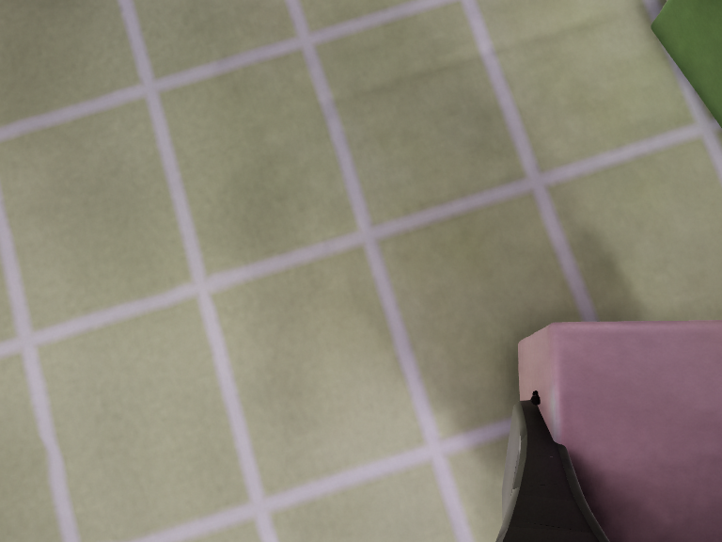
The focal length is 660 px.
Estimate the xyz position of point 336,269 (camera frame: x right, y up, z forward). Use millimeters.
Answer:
(-5, 0, 143)

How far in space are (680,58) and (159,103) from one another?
11.6cm

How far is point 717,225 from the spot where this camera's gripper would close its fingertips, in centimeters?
5.6

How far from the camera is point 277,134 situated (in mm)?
147

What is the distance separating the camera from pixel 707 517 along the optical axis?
93 mm

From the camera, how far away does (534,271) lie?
14.1cm

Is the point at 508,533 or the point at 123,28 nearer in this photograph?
the point at 508,533

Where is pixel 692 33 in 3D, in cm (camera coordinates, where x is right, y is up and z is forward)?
(6.8, 4.9, 13.6)

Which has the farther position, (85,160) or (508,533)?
(85,160)

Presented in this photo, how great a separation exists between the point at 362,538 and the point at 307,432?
2.4 cm

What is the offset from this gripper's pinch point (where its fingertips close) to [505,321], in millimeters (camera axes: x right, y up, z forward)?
(-16, 20, 24)

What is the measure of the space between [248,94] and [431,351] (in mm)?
70

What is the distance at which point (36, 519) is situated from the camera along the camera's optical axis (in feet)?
0.448

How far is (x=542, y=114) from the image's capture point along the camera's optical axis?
5.75 inches

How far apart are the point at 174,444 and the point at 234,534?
2.2 cm

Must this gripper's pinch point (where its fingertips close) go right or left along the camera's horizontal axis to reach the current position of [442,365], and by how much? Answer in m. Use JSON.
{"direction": "left", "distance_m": 0.029}

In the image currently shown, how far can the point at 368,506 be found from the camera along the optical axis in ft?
0.443

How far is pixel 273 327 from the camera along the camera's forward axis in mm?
141

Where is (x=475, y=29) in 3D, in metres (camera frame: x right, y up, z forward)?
(0.026, 0.054, 0.149)

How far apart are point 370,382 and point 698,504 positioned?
6.5 centimetres

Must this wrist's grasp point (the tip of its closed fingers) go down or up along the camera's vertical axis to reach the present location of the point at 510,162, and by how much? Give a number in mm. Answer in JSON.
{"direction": "up", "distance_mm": 54}

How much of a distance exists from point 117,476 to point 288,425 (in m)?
0.037

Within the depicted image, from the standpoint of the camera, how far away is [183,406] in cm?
13.9

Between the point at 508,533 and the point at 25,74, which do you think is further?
the point at 25,74

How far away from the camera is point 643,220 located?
14.2cm
